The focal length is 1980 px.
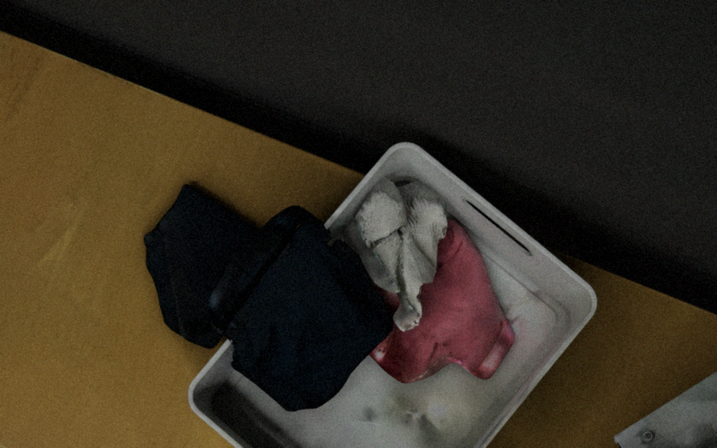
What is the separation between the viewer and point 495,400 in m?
2.289

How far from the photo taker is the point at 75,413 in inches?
90.27

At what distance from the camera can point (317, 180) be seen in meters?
2.335

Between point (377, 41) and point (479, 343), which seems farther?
point (479, 343)

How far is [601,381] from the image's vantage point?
7.534 ft

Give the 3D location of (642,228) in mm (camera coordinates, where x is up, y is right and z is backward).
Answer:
(-5, 323, -2251)

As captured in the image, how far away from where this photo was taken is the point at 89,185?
2.335 metres

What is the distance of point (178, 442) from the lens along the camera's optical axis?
2.287 m

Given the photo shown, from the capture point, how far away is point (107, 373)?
7.546 feet

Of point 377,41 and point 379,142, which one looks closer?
point 377,41

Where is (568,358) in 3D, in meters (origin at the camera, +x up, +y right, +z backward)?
(-0.156, 0.244, -2.301)

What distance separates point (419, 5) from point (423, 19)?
3.7cm

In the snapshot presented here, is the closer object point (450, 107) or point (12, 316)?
point (450, 107)

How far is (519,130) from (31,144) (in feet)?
2.088

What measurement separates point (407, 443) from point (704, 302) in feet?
2.940

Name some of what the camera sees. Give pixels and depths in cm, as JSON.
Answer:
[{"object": "dark blue cloth", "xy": [323, 295], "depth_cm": 214.8}, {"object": "white cloth", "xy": [381, 241], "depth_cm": 221.5}]

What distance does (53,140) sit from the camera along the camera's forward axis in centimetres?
234.4

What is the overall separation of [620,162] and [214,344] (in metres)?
0.542
